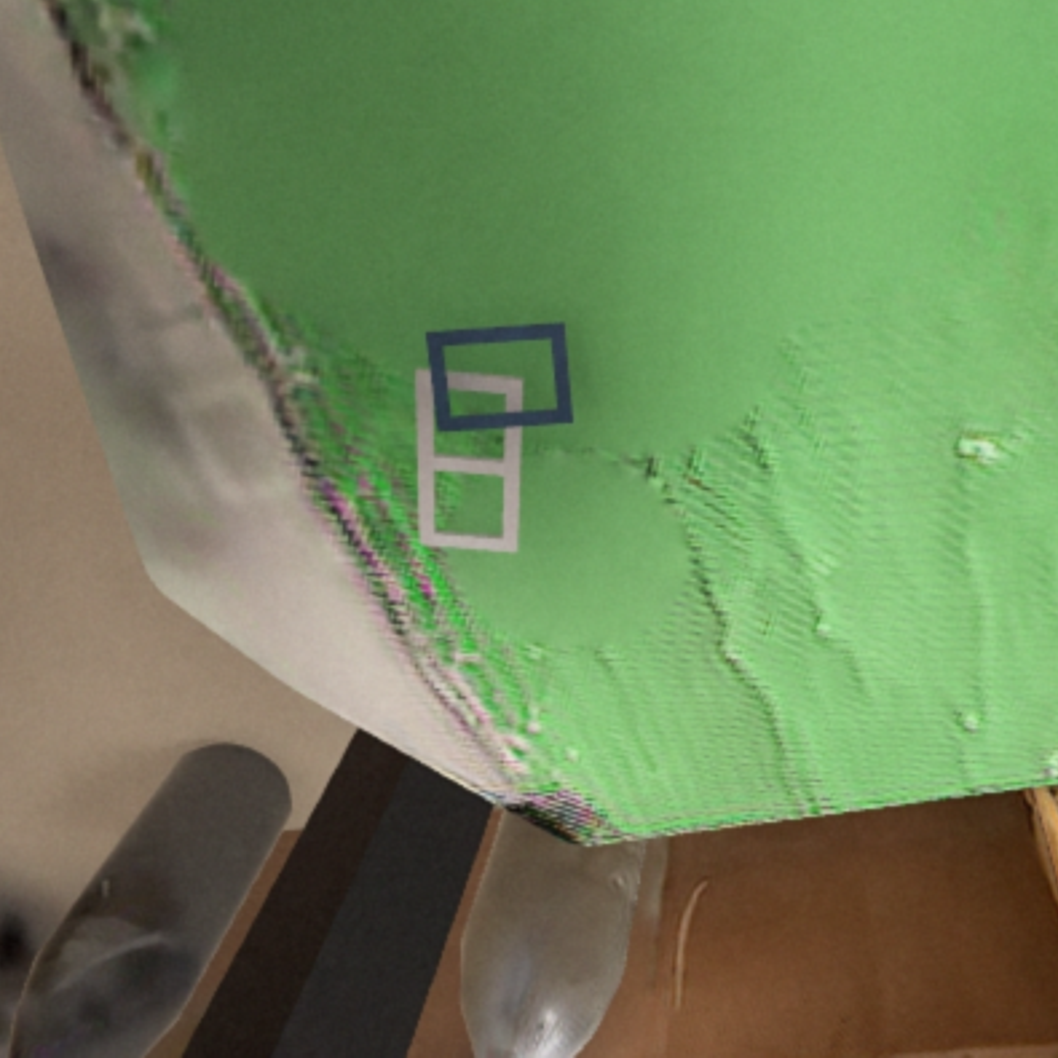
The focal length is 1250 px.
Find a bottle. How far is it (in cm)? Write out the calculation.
Position in the image: (162, 903)
Endpoints: (91, 880), (216, 951)
Apparent size = √((216 − 91)² + (951 − 880)²) = 144 px
Real size ≈ 8.5 cm
Distance from the camera = focal length × real size ÷ apparent size = 1250 × 8.5 ÷ 144 = 73.8 cm
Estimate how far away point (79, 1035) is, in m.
0.663
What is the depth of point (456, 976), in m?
0.730
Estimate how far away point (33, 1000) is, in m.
0.675
